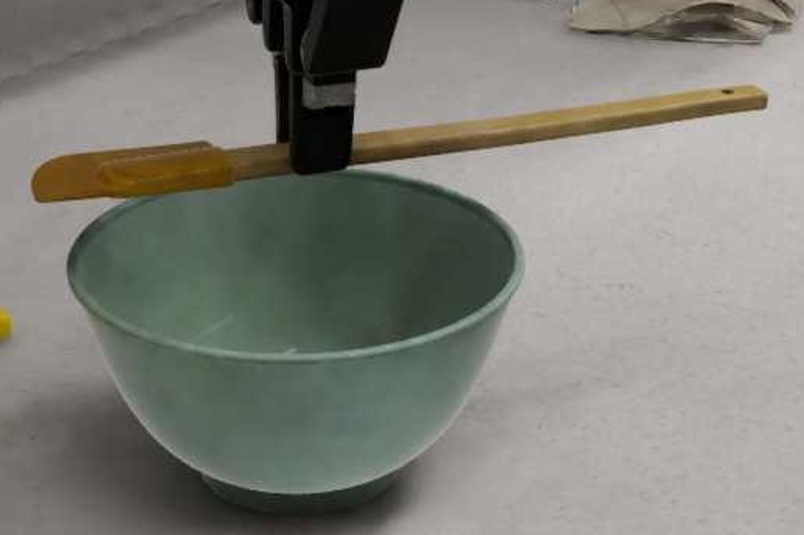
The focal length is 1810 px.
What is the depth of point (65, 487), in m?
0.680
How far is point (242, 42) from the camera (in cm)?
117.0
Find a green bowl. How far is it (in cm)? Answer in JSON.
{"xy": [295, 341], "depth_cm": 73.8}
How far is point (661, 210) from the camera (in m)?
0.920
